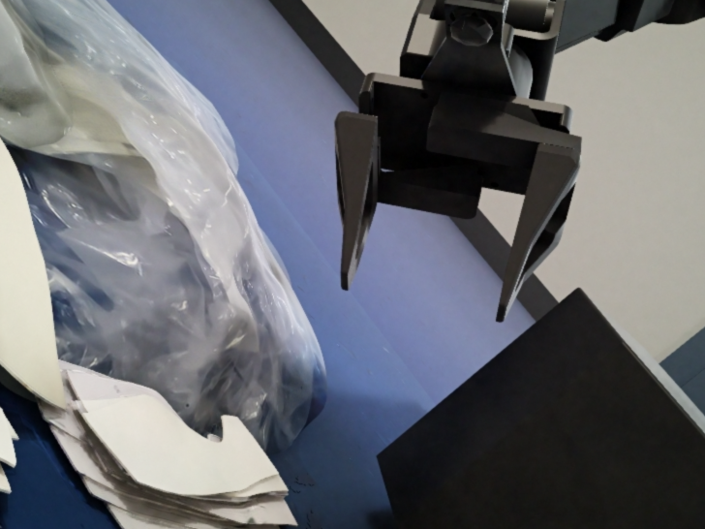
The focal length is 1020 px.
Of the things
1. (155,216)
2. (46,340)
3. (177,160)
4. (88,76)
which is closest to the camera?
(46,340)

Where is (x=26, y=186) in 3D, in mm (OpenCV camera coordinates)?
(-217, -52, 679)

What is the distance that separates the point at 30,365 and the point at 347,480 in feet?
1.303

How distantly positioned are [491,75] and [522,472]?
1.093 feet

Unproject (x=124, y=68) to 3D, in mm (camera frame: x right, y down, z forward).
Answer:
(-187, -161, 838)

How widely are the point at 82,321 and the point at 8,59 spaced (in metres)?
0.191

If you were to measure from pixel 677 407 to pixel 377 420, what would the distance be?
428mm

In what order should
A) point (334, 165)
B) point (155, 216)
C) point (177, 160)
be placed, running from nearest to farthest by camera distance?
point (155, 216)
point (177, 160)
point (334, 165)

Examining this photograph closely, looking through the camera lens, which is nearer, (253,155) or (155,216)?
(155,216)

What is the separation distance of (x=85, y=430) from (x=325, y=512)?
10.81 inches

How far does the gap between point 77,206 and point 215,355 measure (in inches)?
5.40

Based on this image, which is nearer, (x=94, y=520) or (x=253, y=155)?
(x=94, y=520)

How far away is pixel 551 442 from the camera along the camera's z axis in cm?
70.6

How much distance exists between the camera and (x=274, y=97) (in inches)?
85.87

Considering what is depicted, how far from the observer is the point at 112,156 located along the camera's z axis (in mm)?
738

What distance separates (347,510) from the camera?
80.7cm

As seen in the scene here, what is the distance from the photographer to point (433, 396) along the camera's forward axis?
1352 mm

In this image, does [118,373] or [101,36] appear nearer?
[118,373]

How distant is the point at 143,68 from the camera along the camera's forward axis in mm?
866

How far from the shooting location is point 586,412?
0.701 meters

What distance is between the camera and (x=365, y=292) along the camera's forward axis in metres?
1.483

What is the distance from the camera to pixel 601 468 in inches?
27.21

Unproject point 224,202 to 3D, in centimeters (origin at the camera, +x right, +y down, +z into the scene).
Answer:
(-9.5, -4.6, 75.6)
